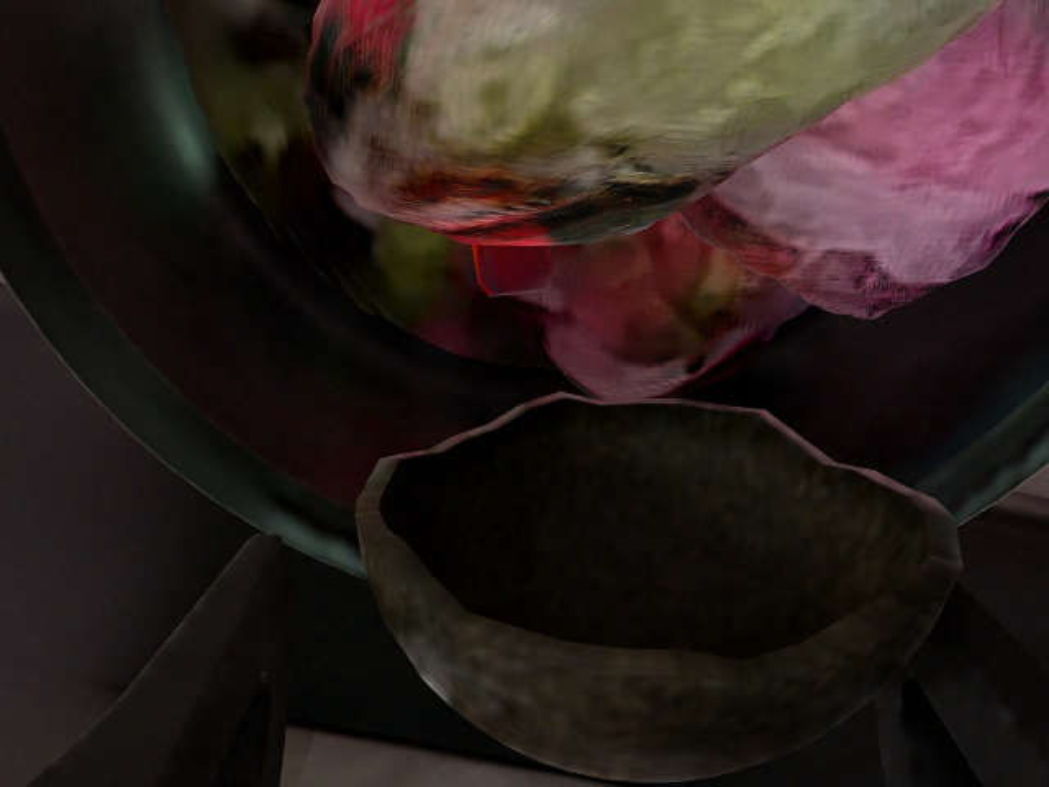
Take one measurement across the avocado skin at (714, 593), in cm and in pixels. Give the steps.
Physical size ≈ 5.2 cm
Edge pixels: (367, 574), (943, 606)
Size in the image = √((943 − 367)² + (606 − 574)²) = 577 px
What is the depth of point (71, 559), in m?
0.242
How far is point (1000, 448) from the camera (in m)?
0.216
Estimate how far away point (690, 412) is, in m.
0.155
